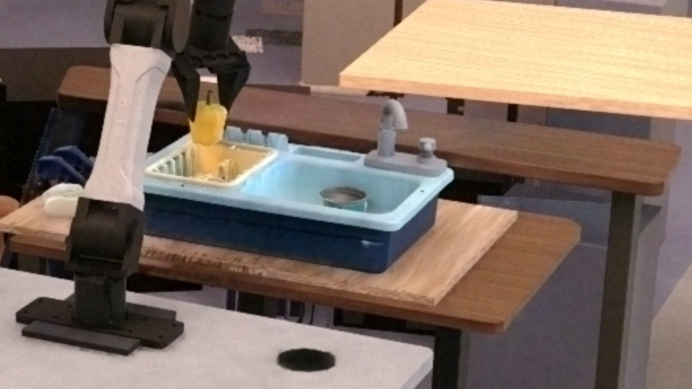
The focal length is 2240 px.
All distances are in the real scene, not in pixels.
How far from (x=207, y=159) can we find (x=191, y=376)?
57.9 cm

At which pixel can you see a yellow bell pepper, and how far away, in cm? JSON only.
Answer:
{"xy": [205, 113], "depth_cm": 305.3}

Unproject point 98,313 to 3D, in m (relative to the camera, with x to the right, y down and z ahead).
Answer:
(-0.298, 0.143, 2.694)

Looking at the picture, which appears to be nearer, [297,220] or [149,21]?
[149,21]

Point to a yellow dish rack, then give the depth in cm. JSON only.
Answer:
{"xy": [216, 157], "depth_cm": 311.9}

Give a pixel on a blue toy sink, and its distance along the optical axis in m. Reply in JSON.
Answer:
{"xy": [361, 243], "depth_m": 2.902}

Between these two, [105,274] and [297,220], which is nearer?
[105,274]

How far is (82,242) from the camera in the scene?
2.69m

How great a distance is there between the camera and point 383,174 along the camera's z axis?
10.045 ft

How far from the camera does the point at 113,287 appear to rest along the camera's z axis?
105.92 inches

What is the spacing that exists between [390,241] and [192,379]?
0.42m

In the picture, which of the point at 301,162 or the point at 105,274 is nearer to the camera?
the point at 105,274

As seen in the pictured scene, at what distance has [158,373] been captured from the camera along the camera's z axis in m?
2.61

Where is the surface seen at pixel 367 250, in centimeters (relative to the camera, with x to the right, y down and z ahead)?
(2.8, 7.2, 290.2)

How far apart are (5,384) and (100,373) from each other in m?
0.11

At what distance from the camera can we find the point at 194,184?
9.739ft

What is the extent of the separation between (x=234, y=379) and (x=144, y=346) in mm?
142

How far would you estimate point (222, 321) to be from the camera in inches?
109.21

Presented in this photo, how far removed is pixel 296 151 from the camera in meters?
3.15

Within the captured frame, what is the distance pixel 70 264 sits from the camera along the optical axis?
2.70m
